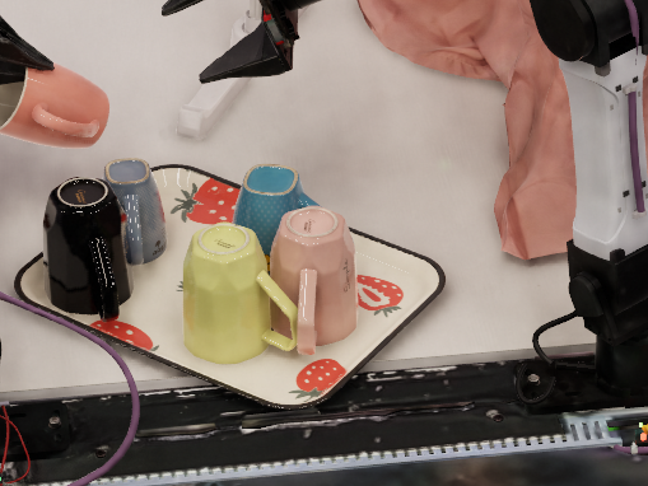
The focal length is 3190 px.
How much distance separates the camera from the yellow green mug at pixel (229, 249)? 2.90m
How much distance separates the camera from the black mug at pixel (92, 288)? 2.98m
How much distance separates the camera from the spot at pixel (308, 134)? 3.25m
How much distance separates the camera from the coral pink mug at pixel (69, 115)? 3.06m
How much distance separates the camera from the light pink mug at pixel (318, 238)? 2.91m
How much distance separates the camera from the spot at pixel (205, 164)? 3.21m
How far would I have to move to get from the coral pink mug at pixel (69, 115) to the yellow green mug at pixel (229, 249) in a straight line? 0.26m
Let me know how far beyond the spot at pixel (245, 423) the spot at pixel (61, 13) sits along the viewing direction. 0.58m
